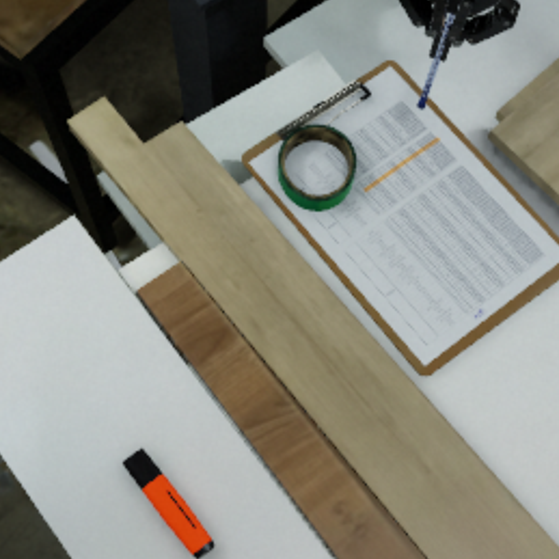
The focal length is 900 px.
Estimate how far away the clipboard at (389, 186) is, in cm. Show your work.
Physical size ≈ 32.1 cm
Edge pixels: (319, 102), (502, 322)
Size in pixels = √((502 - 319)² + (322 - 102)²) = 286 px
Distance from the camera = focal length · physical size / size in pixels = 900 · 32.1 / 286 = 101.0 cm
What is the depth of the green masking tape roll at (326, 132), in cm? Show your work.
Physical size ≈ 9.9 cm
Edge pixels: (317, 125), (317, 211)
Size in pixels = 211 - 125 = 86 px
Distance from the camera = focal length · physical size / size in pixels = 900 · 9.9 / 86 = 103.6 cm
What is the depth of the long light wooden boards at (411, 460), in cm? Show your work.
Physical size ≈ 10.6 cm
Edge pixels: (373, 494), (451, 425)
Size in pixels = √((451 - 373)² + (494 - 425)²) = 104 px
Distance from the camera = focal length · physical size / size in pixels = 900 · 10.6 / 104 = 91.7 cm
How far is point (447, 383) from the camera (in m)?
0.931
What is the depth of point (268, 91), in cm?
108.6
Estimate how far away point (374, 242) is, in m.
0.968
